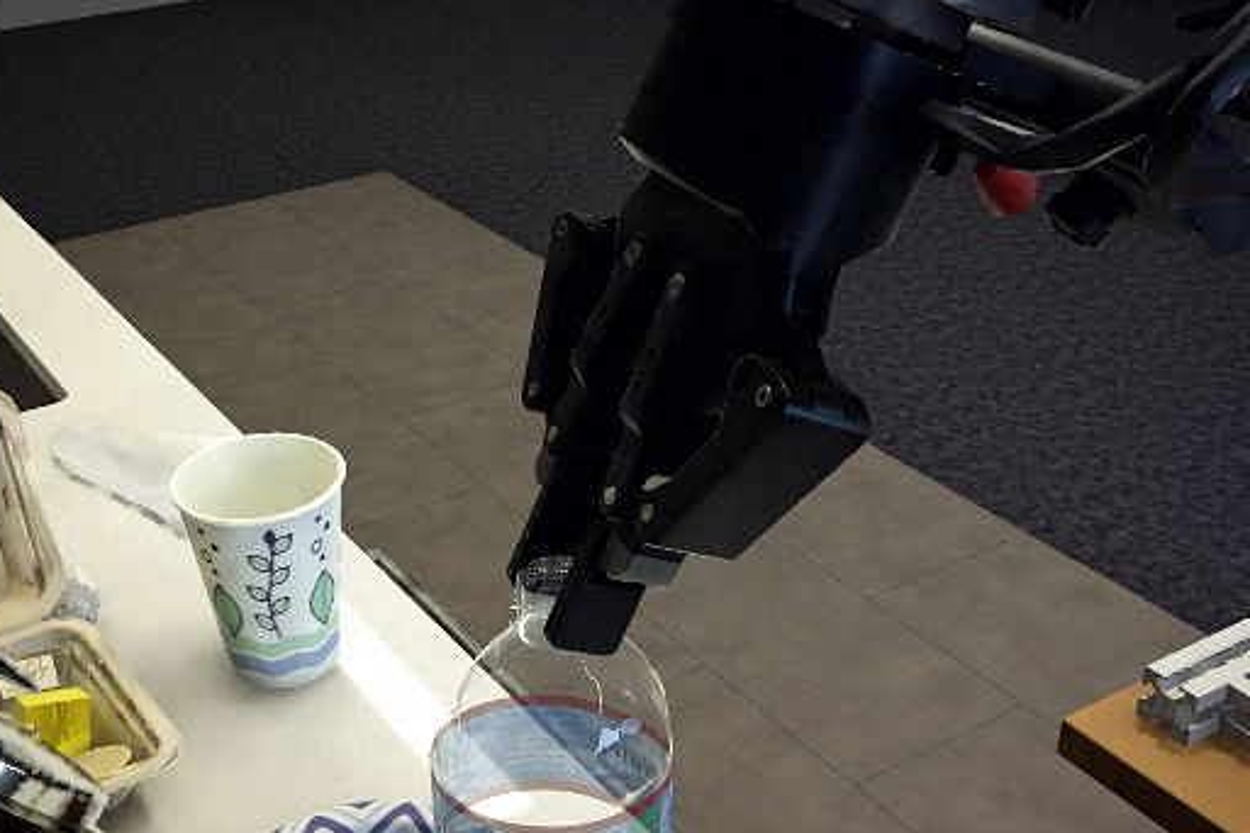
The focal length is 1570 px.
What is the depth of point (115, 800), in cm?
74.1
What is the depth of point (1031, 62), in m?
0.408
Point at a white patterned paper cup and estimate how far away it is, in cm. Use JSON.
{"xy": [288, 529], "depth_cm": 76.6}
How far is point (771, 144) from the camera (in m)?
0.359
